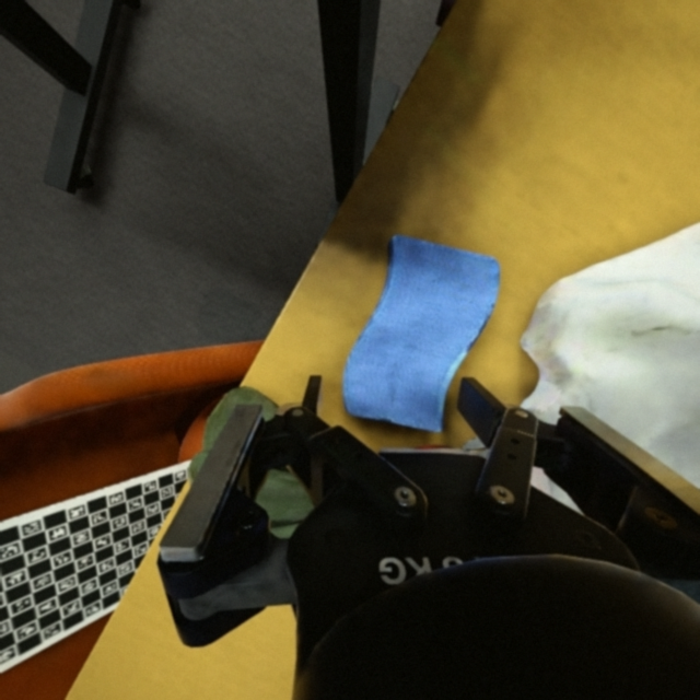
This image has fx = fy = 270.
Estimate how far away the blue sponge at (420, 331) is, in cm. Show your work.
Real size ≈ 10.6 cm
Edges: (389, 422), (451, 247)
Size in the image = √((451 − 389)² + (422 − 247)²) = 186 px
Depth = focal length × real size / size in the image = 270 × 10.6 / 186 = 15.4 cm
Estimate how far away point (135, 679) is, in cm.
21.3
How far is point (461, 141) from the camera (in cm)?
16.2
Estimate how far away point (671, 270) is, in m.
0.15
